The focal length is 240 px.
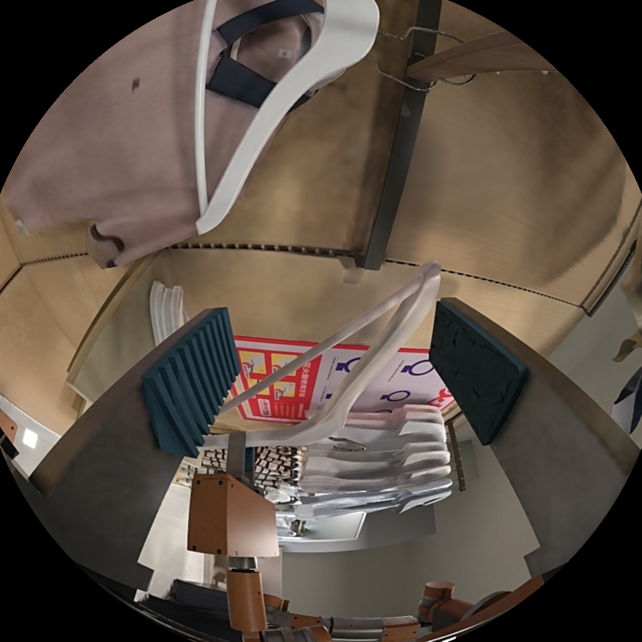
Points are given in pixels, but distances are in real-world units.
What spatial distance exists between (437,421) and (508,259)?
2.403 ft

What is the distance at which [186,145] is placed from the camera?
19.7 cm

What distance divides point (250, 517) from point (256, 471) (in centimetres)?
111.3

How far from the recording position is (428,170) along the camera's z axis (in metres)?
0.30

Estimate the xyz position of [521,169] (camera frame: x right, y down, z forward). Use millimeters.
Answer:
(373, -281, 263)

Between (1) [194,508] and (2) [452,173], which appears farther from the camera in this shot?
(2) [452,173]

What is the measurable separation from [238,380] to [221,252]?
1.640 feet

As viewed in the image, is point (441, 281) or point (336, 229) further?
point (441, 281)

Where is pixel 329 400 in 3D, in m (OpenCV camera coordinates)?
(0.010, 0.096, 0.275)

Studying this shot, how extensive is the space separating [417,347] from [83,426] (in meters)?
0.70

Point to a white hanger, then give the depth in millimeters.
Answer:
(328, 56), 102 millimeters

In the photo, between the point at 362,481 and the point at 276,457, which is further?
the point at 276,457

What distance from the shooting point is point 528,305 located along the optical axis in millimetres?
521

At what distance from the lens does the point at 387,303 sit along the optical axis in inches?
7.73

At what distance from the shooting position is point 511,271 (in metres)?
0.44

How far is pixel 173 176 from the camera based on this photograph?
21.9cm

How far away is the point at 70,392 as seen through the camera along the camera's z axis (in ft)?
1.98

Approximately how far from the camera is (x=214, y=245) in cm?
40.7
